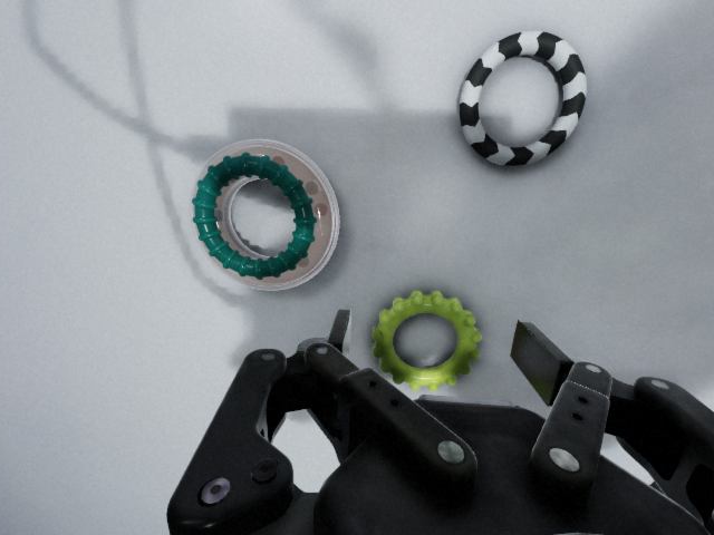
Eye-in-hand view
Camera distance of the dark green ring at pixel (260, 167)? Tell me briefly.
Answer:
Estimated at 14 cm.
please estimate depth for point (11, 168)
Tell me briefly.
Answer:
I'd say 19 cm.
Which is nearer to the camera, would you say: point (602, 52) or point (177, 79)? Tell me briefly.
Answer:
Point (602, 52) sits closer.
how about point (201, 232), is it farther than 29 cm from the camera
Answer:
No.
What's the 3D distance point (307, 371) to the dark green ring at pixel (260, 167)? Tell me briefly.
Answer:
About 9 cm apart.
Could you work out the distance between point (602, 52) and point (177, 79)? Tell me briefly.
Answer:
~22 cm
Could you estimate how far point (252, 360) is from the camera? Tell me briefly.
Answer:
That's 10 cm.
